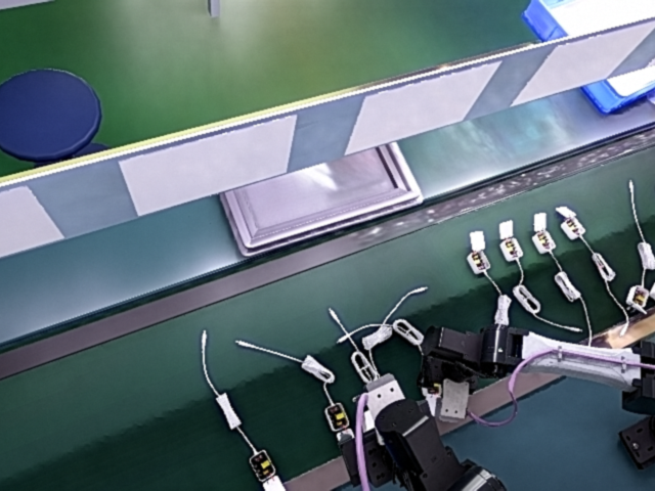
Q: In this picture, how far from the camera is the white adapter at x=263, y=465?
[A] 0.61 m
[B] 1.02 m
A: [B] 1.02 m
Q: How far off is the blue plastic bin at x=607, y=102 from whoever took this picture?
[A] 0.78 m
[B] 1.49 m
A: [B] 1.49 m
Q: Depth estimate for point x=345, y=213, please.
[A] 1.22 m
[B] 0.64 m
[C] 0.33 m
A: [A] 1.22 m
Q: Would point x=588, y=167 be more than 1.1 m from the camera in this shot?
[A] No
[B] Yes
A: [B] Yes
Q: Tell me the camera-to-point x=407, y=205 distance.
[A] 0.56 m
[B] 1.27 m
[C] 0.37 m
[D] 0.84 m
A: [B] 1.27 m
